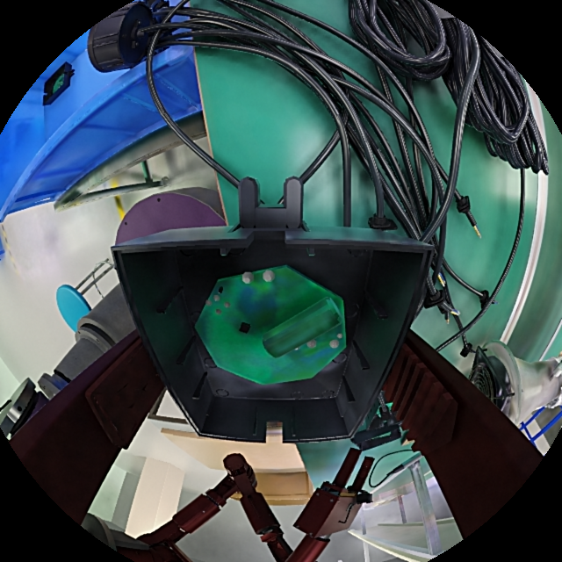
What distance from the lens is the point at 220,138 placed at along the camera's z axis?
0.442ft

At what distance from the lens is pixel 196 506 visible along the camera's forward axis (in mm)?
313

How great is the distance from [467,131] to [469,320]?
229 millimetres

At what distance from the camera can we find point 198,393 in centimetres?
7.7

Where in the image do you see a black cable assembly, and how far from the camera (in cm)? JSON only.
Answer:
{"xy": [415, 73], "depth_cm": 8.5}

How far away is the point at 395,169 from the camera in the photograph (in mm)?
138

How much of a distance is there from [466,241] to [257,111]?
0.23 meters

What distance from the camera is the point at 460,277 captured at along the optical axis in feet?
0.61

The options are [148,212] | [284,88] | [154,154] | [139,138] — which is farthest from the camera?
[148,212]

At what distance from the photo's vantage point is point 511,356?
147 millimetres

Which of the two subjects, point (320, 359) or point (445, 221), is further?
point (445, 221)

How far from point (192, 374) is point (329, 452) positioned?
0.50 m

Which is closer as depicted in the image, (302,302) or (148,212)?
(302,302)

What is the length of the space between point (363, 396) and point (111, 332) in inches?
18.19

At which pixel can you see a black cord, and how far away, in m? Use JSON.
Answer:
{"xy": [378, 221], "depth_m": 0.145}

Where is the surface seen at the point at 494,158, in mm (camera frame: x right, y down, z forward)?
(223, -128, 121)

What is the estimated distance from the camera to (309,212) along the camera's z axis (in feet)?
0.53

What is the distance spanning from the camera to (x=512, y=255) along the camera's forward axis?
13.7 cm

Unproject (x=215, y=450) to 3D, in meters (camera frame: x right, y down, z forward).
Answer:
(-0.287, 0.745, 0.724)
